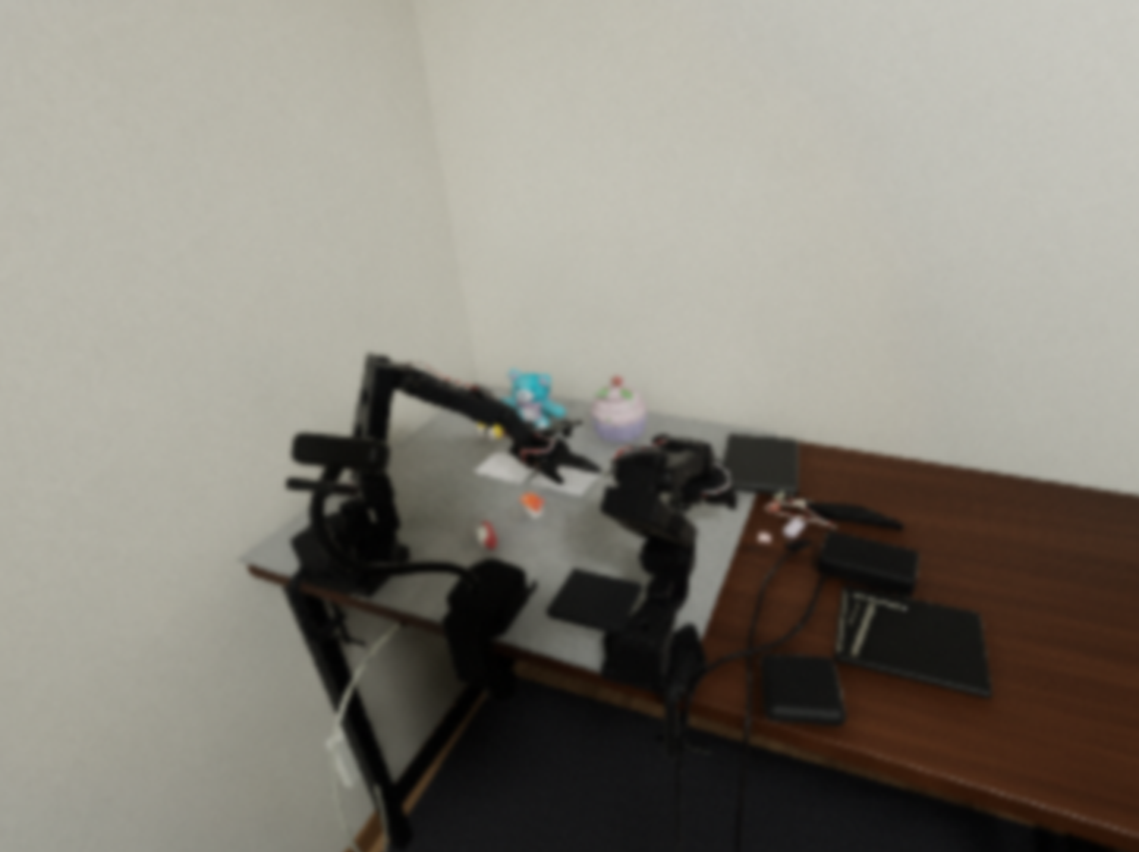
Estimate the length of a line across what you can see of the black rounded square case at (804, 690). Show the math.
Physical size ≈ 7.4 cm
Endpoints: (761, 690), (840, 690)
Size in pixels = 840 - 761 = 79 px
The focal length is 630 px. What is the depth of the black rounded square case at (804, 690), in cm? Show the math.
Depth = focal length * physical size / size in pixels = 630 * 7.4 / 79 = 59.0 cm
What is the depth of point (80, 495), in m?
0.644
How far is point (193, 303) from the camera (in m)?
0.720
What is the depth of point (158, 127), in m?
0.657
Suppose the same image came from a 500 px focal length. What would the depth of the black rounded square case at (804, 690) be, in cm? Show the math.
Depth = focal length * physical size / size in pixels = 500 * 7.4 / 79 = 46.8 cm
